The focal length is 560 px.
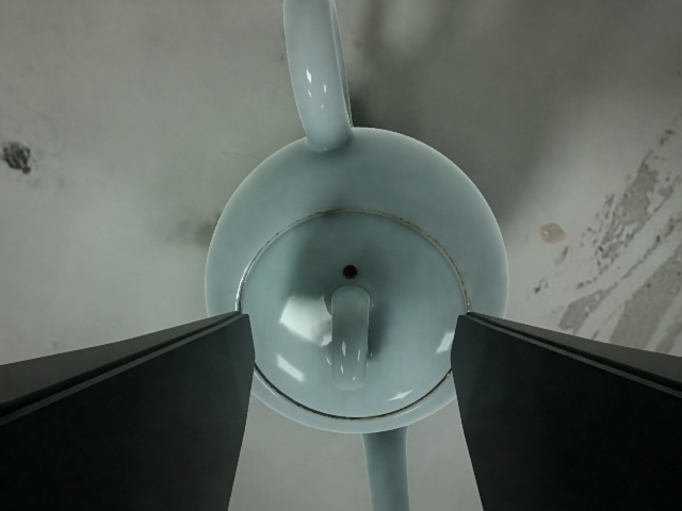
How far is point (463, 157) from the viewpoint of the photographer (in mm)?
178

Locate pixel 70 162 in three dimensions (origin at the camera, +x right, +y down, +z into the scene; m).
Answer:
(-0.087, -0.030, 0.180)

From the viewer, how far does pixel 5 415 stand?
0.097 ft

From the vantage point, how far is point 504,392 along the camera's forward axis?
0.067 meters

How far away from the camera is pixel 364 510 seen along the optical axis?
220 mm

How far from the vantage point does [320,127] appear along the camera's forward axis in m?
0.105

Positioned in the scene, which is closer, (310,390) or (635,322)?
(310,390)

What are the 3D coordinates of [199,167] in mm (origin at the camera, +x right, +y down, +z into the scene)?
(-46, -28, 180)

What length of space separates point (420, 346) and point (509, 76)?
0.102 metres

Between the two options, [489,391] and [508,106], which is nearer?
[489,391]

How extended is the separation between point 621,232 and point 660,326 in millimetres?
39

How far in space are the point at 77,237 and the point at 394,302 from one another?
12.8cm

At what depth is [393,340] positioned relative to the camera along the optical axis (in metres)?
0.109

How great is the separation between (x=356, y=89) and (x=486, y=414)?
123mm

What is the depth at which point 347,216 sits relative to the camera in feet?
0.348

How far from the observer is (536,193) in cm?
18.2
